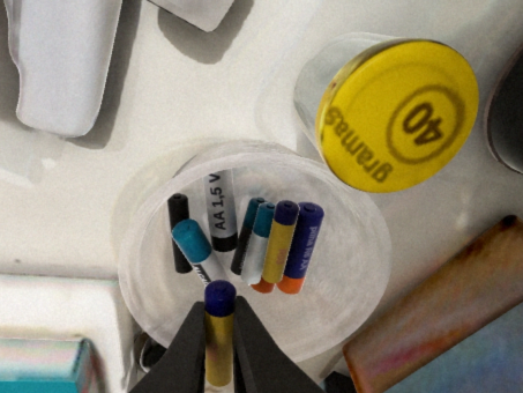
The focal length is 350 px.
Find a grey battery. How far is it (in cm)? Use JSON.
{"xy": [219, 230], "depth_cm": 16.1}
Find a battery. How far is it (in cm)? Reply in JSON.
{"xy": [307, 210], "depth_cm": 14.8}
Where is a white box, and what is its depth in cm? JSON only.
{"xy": [52, 313], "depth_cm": 17.0}
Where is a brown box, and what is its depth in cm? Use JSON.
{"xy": [451, 310], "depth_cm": 17.1}
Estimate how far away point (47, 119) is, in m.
0.121
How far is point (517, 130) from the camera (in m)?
0.134
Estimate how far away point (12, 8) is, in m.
0.106
